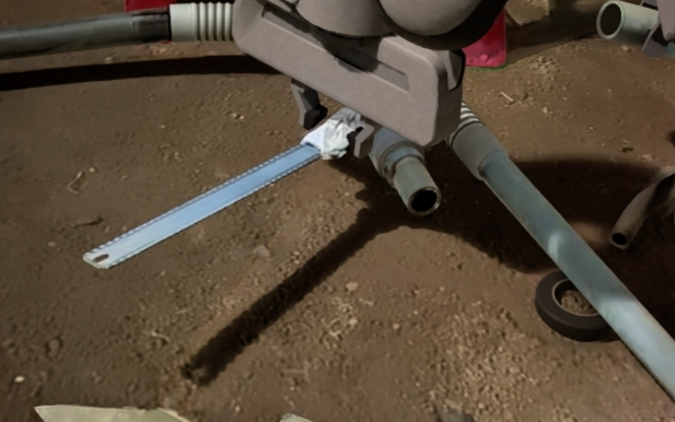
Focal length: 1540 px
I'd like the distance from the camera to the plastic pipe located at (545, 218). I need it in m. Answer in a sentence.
Relative to the camera, the plastic pipe located at (545, 218) sits at a depth of 1.26 m.
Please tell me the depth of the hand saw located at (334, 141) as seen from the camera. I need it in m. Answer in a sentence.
As far as I can tell, the hand saw located at (334, 141) is 1.20 m from the camera.
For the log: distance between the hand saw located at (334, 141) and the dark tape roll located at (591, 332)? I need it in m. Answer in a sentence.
distance from the hand saw located at (334, 141) to the dark tape roll located at (591, 332) is roughly 0.25 m
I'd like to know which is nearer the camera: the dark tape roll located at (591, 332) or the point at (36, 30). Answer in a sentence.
From the camera's viewpoint, the closer of the dark tape roll located at (591, 332) and the point at (36, 30) is the dark tape roll located at (591, 332).
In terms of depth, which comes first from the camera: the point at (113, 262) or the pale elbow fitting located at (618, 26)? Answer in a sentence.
Checking the point at (113, 262) against the pale elbow fitting located at (618, 26), the one with less depth is the point at (113, 262).
